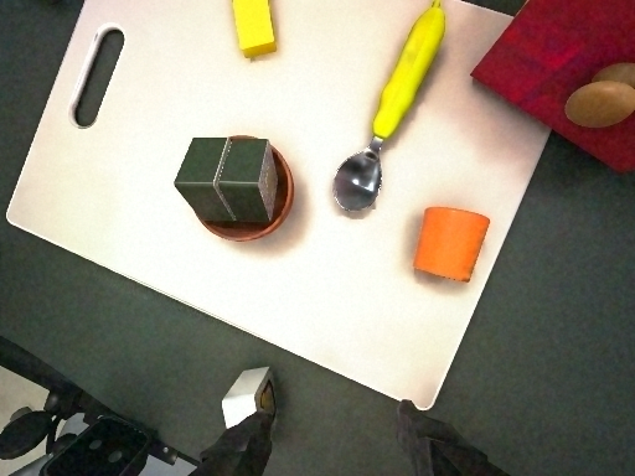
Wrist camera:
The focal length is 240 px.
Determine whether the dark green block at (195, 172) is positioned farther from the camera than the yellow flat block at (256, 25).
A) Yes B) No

B) No

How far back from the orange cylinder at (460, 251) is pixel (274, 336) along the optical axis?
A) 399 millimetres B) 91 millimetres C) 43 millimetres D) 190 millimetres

C) 43 millimetres

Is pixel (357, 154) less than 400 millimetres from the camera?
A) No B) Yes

B) Yes

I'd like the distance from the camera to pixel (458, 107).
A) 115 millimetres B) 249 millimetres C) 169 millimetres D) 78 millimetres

C) 169 millimetres

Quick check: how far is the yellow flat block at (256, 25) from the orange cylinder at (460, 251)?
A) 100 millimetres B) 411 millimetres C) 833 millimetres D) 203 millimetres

D) 203 millimetres

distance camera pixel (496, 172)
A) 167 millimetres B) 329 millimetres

A) 167 millimetres

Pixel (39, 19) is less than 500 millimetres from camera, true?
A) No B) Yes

B) Yes

